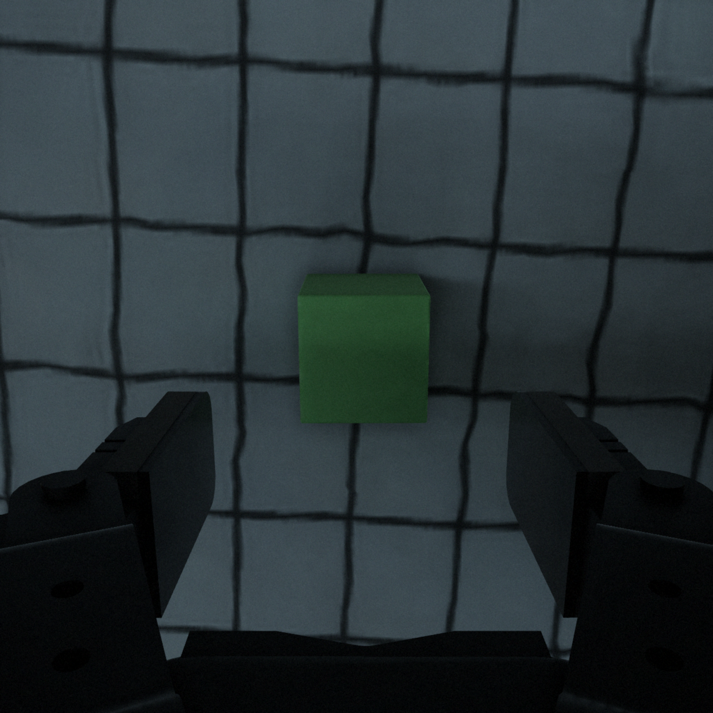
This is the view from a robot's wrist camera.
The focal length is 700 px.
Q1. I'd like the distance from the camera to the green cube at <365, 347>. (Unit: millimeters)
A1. approx. 185 mm

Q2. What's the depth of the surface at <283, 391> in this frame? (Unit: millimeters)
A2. approx. 228 mm

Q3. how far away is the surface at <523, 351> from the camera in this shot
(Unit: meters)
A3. approx. 0.224 m

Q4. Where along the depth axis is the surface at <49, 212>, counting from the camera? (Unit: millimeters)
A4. approx. 213 mm

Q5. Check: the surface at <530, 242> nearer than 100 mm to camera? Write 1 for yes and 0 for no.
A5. 0

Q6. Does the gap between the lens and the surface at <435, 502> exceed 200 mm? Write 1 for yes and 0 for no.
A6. 1

